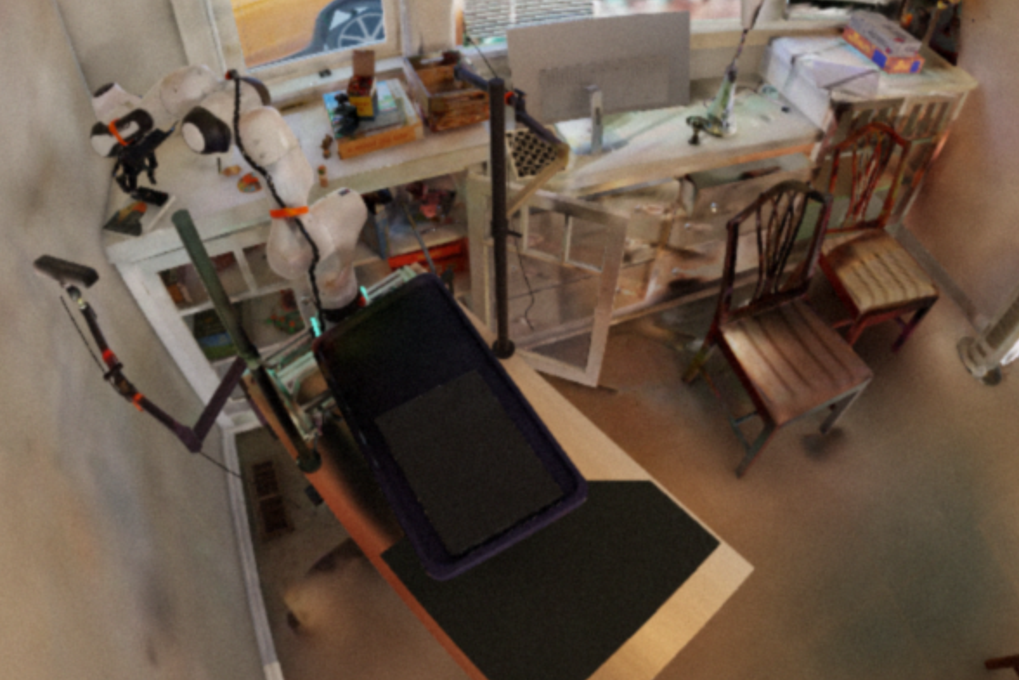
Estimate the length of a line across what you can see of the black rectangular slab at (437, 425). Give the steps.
True size ≈ 33.2 cm
Opposite edges: (369, 467), (512, 381)
Apparent size = sqrt((512 - 369)^2 + (467 - 381)^2) = 167 px
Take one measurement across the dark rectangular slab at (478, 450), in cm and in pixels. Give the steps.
True size ≈ 23.1 cm
Opposite edges: (412, 489), (518, 428)
Apparent size = sqrt((518 - 412)^2 + (489 - 428)^2) = 122 px
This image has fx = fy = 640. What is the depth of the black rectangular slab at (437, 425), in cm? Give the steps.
Distance from the camera = focal length * true size / apparent size = 640 * 33.2 / 167 = 127.2 cm
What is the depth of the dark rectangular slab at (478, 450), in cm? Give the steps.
Distance from the camera = focal length * true size / apparent size = 640 * 23.1 / 122 = 121.2 cm
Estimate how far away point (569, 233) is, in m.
1.90
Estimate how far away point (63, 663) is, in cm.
75.3
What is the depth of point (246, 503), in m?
2.18
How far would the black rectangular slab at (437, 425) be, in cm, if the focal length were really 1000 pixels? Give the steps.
Distance from the camera = focal length * true size / apparent size = 1000 * 33.2 / 167 = 198.8 cm
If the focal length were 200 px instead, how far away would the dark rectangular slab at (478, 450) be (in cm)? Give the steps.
Distance from the camera = focal length * true size / apparent size = 200 * 23.1 / 122 = 37.9 cm
